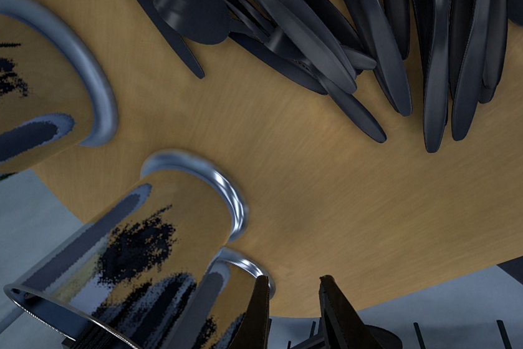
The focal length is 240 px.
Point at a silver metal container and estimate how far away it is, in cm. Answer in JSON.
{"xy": [95, 276], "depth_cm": 16.6}
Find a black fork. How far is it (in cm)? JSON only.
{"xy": [284, 47], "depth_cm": 15.4}
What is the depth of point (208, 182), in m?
0.265
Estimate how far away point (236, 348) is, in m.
0.073
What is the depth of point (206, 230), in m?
0.241
